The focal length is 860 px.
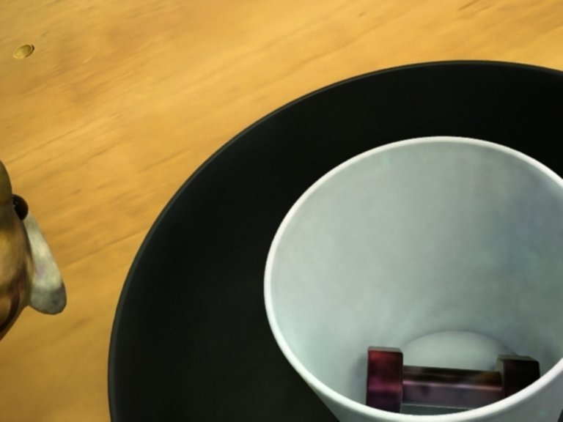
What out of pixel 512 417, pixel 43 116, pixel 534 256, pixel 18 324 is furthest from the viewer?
pixel 43 116

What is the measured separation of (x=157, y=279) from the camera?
25.0cm

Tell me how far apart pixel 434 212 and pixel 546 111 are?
0.05 m

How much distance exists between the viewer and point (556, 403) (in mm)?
194

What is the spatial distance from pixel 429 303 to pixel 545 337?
0.04m

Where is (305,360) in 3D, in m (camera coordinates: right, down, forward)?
(0.006, 0.037, 0.209)

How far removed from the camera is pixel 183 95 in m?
0.38

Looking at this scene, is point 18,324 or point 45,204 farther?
point 45,204

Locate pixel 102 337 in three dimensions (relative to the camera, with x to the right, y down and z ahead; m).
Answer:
(-0.066, 0.046, 0.314)

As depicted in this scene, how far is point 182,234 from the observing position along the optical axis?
25.8 cm

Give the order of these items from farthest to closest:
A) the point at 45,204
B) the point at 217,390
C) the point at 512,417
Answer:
1. the point at 45,204
2. the point at 217,390
3. the point at 512,417

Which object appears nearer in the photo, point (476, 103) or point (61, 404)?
point (476, 103)

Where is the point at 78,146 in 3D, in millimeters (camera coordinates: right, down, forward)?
(-90, -29, 378)

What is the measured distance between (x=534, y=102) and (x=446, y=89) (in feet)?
0.09

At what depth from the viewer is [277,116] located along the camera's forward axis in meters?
0.27

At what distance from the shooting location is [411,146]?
0.22 metres

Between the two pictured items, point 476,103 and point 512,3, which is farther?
point 512,3

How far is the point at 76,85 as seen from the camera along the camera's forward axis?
40.3 cm

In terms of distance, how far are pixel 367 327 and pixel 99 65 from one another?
0.21 m

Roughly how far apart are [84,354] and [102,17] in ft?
0.63

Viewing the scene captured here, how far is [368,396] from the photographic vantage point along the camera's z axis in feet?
0.78

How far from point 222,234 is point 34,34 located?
0.22 metres

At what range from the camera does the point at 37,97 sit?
40.5cm
